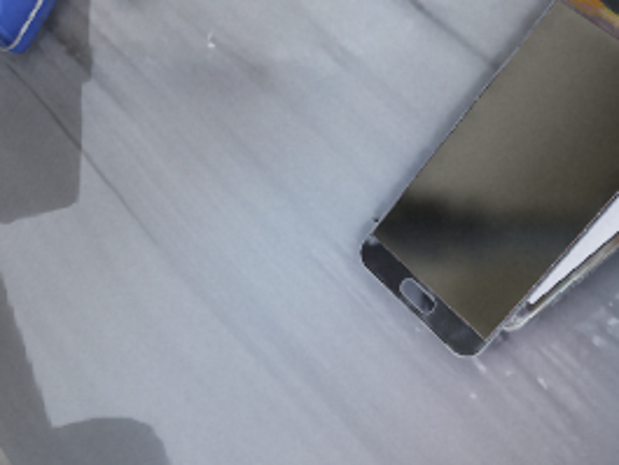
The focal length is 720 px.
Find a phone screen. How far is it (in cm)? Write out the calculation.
Pixel: (606, 108)
Edge pixels: (474, 99), (604, 214)
Size in the image = √((604 − 474)² + (214 − 99)²) = 174 px
Real size ≈ 6.7 cm
Depth = focal length × real size ÷ size in the image = 720 × 6.7 ÷ 174 = 27.7 cm
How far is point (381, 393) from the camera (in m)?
0.299
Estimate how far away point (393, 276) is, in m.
0.289
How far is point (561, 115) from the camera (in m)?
0.263
